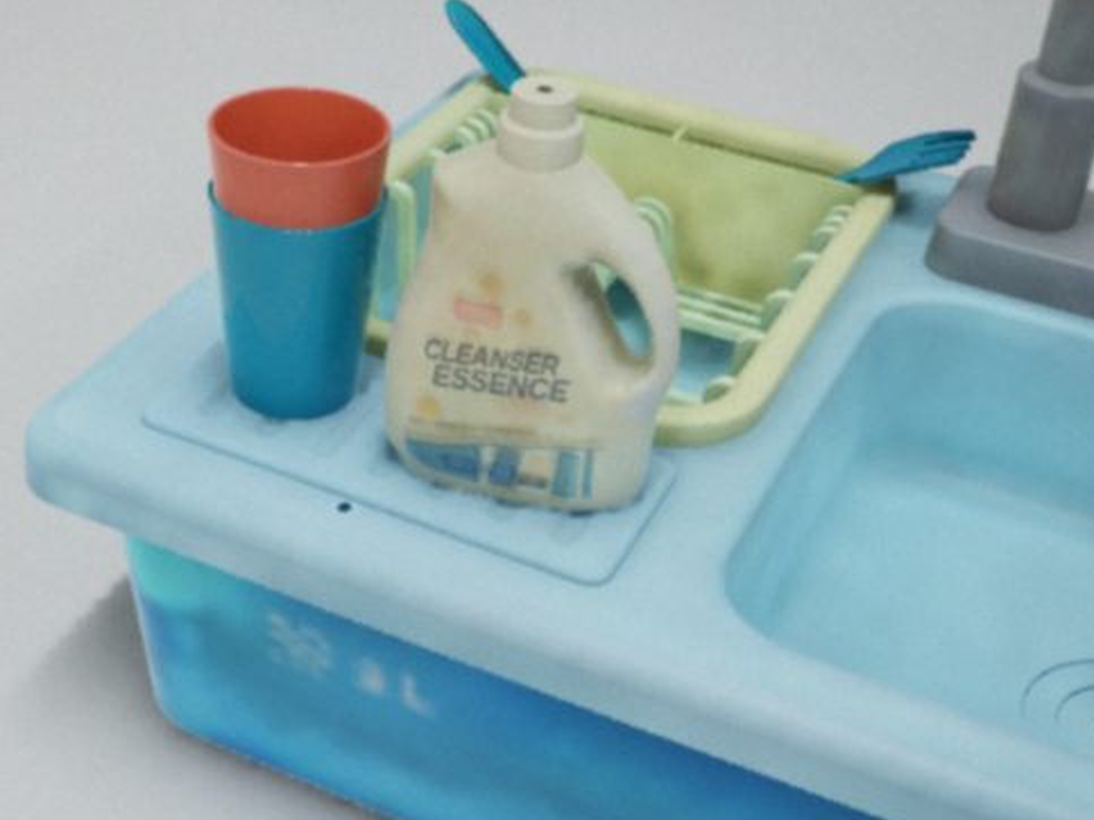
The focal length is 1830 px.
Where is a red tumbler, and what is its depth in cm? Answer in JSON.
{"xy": [270, 141], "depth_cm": 42.3}
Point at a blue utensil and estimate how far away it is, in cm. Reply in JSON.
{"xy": [472, 32], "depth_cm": 57.8}
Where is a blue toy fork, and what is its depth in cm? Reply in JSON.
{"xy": [941, 146], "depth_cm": 53.0}
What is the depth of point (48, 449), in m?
0.423
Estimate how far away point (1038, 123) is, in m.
0.490
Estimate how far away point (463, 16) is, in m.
0.579
